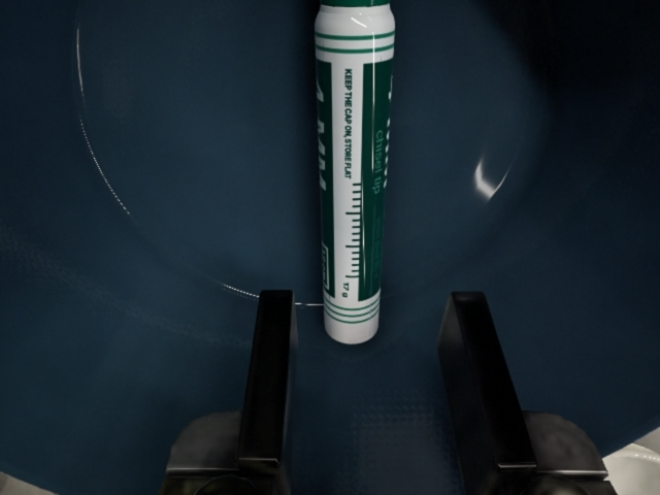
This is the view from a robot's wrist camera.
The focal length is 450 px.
the point at (332, 206) minus the point at (477, 413) depth (millimeters): 35
sensor-to-green white marker at (351, 261) distance (millimeters): 122
the point at (108, 347) or the point at (457, 448) in front: point at (457, 448)
the green white marker at (351, 261) ↔ the point at (104, 203) distance (millimeters): 69
distance from camera to the point at (305, 375) (millimeters): 143
